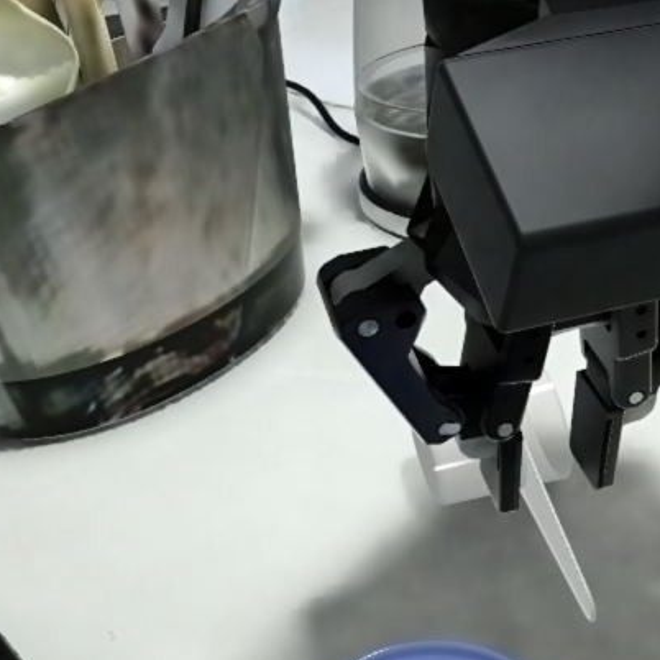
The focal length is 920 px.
- So how far is the utensil holder at 192,212 from the spot at 613,646? (Unit: centimetres)
= 23.2
- Tell me how far into the scene the utensil holder at 192,212 sits, measured from the camera. (Unit: centimetres)
= 38.8
- For the spot at 160,148 and the spot at 524,319, which is farther from the camera?
= spot at 160,148
- In this picture, how far from the camera is the spot at 151,606? (Unit: centimetres)
= 32.4
